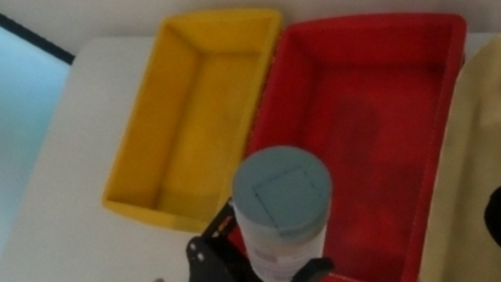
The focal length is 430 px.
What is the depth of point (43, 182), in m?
0.679
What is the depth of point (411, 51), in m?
0.411
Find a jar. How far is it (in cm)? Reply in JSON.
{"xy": [278, 272], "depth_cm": 24.3}
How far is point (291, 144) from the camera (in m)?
0.463
